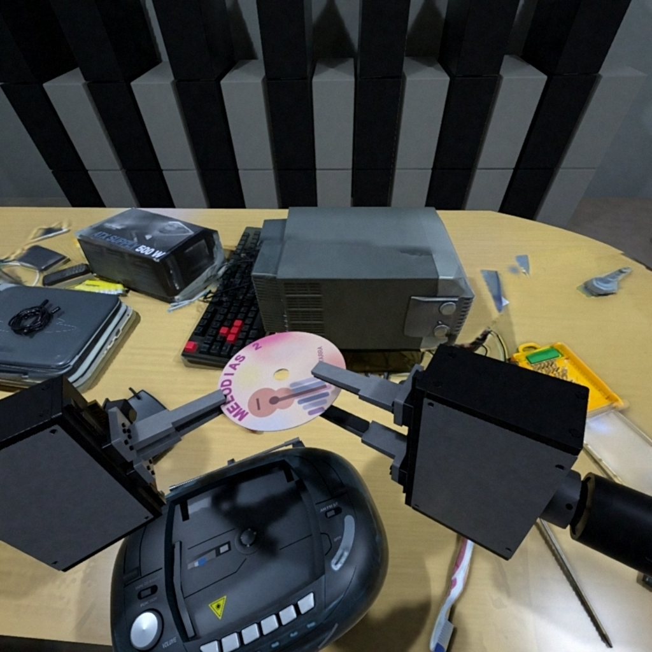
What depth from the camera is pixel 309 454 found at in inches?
16.24

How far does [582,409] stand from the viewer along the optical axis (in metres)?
0.183

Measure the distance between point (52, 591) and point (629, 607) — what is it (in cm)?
69.1

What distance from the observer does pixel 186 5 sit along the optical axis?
1.485 metres

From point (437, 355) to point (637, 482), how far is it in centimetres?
50.8

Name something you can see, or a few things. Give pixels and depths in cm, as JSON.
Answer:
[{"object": "small laptop", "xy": [115, 321], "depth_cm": 69.7}, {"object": "cd", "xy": [293, 354], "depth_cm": 34.8}, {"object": "long screwdriver", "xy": [606, 636], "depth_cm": 39.1}, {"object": "large grey box", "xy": [392, 310], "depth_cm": 52.0}]

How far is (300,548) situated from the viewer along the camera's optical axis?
362mm

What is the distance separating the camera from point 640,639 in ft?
1.292

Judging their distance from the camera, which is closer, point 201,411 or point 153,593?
point 201,411

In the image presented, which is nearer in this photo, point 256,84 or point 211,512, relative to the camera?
point 211,512

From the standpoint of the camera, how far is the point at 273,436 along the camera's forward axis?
566 mm

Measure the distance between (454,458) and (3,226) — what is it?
4.383ft

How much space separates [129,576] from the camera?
13.10 inches

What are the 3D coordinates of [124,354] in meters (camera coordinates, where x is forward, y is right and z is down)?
(0.687, -0.391, 0.055)

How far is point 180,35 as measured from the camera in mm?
1559

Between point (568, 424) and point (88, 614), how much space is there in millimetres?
554

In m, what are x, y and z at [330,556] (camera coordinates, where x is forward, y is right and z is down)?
(0.338, 0.004, 0.220)

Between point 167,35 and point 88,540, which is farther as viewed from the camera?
point 167,35
